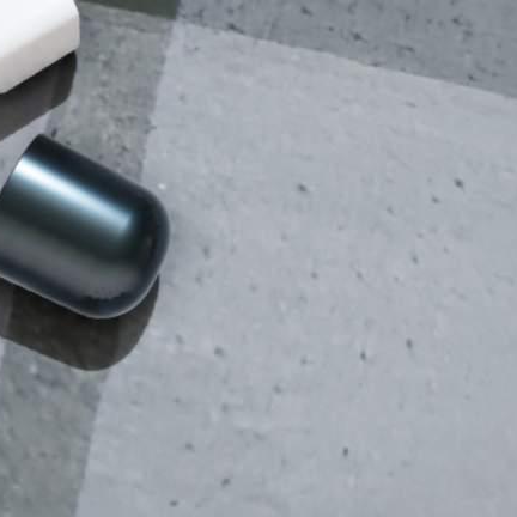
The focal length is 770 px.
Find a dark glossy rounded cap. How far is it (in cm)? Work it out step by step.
Position in the image: (58, 248)
Opposite edges: (0, 193), (156, 276)
Span in the image = sqrt((156 - 0)^2 + (276 - 193)^2) = 177 px
Physical span: about 4.1 cm
Distance = focal length * physical span / span in the image = 770 * 4.1 / 177 = 17.8 cm
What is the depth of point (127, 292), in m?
0.187
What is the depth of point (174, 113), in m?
0.225
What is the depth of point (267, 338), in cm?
21.8
